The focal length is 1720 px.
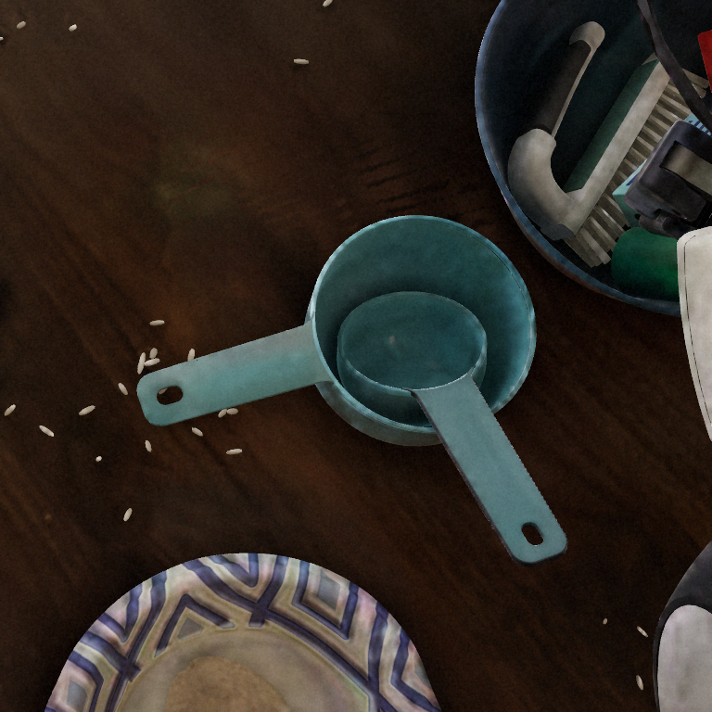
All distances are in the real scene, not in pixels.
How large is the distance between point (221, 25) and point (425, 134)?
10.2 centimetres

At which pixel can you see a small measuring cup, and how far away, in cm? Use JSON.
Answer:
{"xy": [399, 368], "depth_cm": 71.8}

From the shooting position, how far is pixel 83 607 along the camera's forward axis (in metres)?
0.668

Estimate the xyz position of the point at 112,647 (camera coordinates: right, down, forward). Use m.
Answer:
(-0.090, 0.107, 0.632)

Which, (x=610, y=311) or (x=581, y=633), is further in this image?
(x=610, y=311)

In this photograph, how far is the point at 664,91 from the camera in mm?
762

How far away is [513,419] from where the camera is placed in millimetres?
727

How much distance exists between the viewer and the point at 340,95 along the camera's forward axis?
0.756 metres

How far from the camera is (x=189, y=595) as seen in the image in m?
0.644

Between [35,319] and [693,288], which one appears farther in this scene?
[35,319]

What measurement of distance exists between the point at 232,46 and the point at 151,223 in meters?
0.092

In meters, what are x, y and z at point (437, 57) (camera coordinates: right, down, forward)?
(0.036, -0.134, 0.772)

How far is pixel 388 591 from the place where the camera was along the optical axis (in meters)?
0.694

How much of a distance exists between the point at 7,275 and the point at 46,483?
0.088 metres

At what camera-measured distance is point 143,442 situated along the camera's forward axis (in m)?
0.692

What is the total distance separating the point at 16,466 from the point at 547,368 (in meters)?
0.228

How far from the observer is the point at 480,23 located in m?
0.781

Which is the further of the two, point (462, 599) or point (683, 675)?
point (462, 599)
